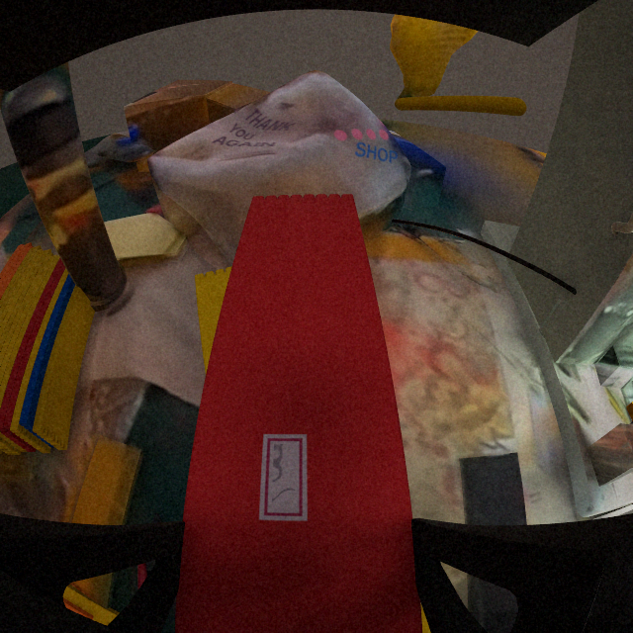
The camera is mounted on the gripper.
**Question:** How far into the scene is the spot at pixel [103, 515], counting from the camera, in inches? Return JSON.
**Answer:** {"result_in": 6.4}

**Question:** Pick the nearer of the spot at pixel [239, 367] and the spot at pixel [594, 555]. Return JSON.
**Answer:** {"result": "spot at pixel [594, 555]"}

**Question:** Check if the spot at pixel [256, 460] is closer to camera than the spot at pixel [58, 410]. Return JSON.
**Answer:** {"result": true}

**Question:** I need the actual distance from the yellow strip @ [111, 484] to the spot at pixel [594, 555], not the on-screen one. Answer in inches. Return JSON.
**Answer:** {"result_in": 10.0}

